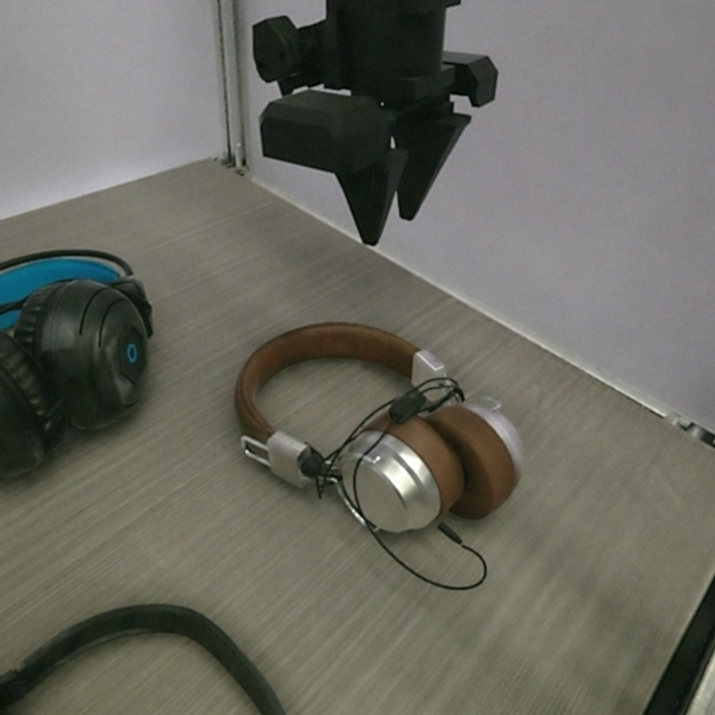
how far between point (546, 507) and the brown headphones near (477, 470)
=> 8.9 cm
Between point (546, 507) and the brown headphones near (477, 470), which is at greater depth?
=> point (546, 507)
Tell me if point (496, 425) is beyond 60 cm from the camera. (yes/no)
=> no
What depth does the camera see point (175, 495) at?
=> 37.7 cm
